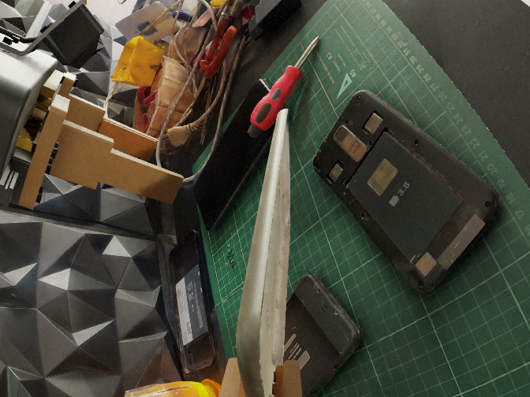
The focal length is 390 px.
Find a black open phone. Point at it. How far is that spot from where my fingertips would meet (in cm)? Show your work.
Where the fingertips would meet: pixel (265, 374), depth: about 10.3 cm
Black open phone: pixel (442, 252), depth: about 20.1 cm
Forward = object depth - fingertip depth = 20.1 - 10.3 = 9.8 cm
Right of the fingertips: about 8.6 cm
Down from the fingertips: about -1.7 cm
Total distance = sqrt(forward^2 + right^2 + down^2) = sqrt(9.8^2 + 8.6^2 + (-1.7)^2) = 13.1 cm
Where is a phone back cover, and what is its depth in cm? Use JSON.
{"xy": [254, 319], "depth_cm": 7.4}
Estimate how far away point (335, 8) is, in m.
0.334
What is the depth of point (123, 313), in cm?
37.7
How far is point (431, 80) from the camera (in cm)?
24.1
